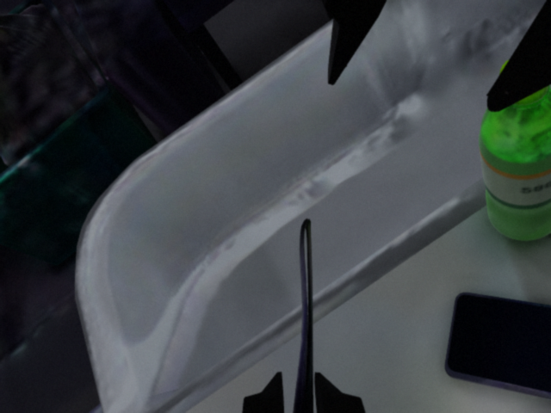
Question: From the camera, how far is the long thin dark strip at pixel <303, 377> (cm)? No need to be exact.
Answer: 20 cm

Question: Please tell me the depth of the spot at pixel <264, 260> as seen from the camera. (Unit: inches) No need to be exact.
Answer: 35 in

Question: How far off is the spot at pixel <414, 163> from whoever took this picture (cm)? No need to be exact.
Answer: 88 cm

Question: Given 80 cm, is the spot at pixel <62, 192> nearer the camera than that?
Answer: no

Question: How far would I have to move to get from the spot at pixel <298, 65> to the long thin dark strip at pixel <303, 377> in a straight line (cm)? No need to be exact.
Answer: 64 cm

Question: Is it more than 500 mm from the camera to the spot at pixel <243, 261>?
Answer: yes

